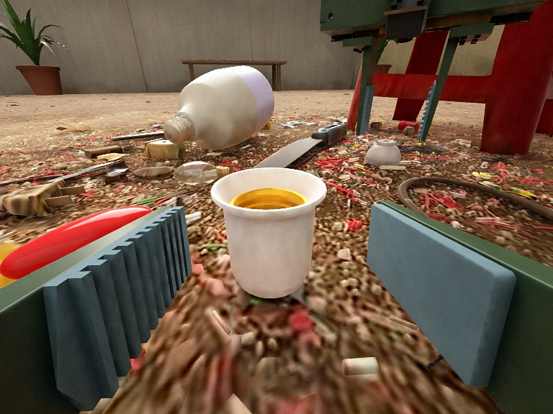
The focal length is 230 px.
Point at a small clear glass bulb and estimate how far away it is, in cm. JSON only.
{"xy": [191, 172], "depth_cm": 18.6}
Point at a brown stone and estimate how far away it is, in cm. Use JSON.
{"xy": [150, 171], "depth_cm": 21.1}
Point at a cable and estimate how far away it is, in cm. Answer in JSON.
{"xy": [531, 205], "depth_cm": 15.2}
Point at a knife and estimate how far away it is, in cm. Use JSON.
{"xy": [286, 154], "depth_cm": 25.7}
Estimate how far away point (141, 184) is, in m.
0.203
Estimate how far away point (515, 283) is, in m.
0.036
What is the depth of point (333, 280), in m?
0.101
